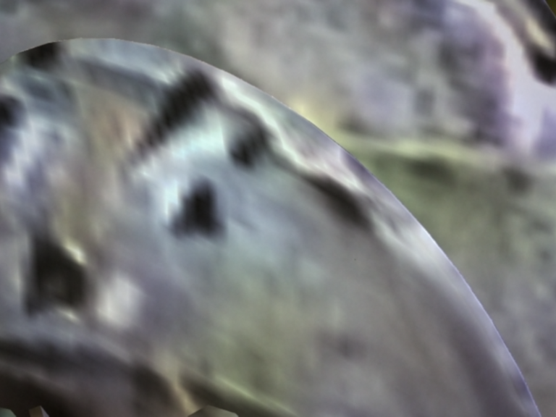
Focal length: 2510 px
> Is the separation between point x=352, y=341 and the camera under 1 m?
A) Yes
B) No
A)
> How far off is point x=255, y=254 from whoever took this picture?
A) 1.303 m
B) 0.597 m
B)
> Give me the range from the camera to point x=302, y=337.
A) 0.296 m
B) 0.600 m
B)
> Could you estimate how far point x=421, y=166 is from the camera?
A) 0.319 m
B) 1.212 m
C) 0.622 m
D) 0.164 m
C)
